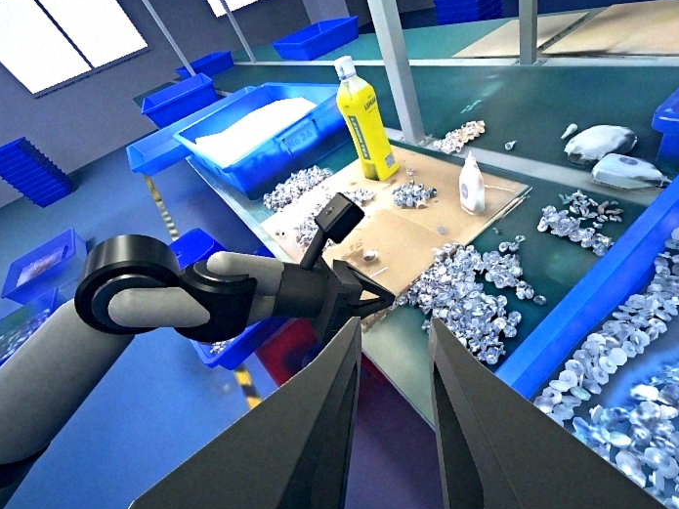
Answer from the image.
Question: Give me the range from the camera to the blue crate at (264,115). Use centimetres.
Answer: 128.8 centimeters.

Question: Along the viewing direction, how far away is point (417,501)? Use centimetres.
Answer: 87.8 centimeters.

Question: Can you tell how far point (349,111) is from the camera? Use centimetres.
Answer: 59.4 centimeters.

Question: I wonder if point (390,396) is further away from the camera than point (667,56). Answer yes or no.
Answer: Yes.

Question: Please give distance of the blue crate at (264,115) from point (112,256). Use centimetres.
Answer: 116.1 centimeters.

Question: distance camera point (112,256)
Use centimetres.
Answer: 26.1 centimeters.

Question: How far would I have to move to get from point (417,501) to point (349,111) in a straight line? Use centimetres.
Answer: 101.7 centimeters.

Question: Tell me how far into the scene point (293,369) sits, measured from the camera. Use centimetres.
Answer: 96.3 centimeters.

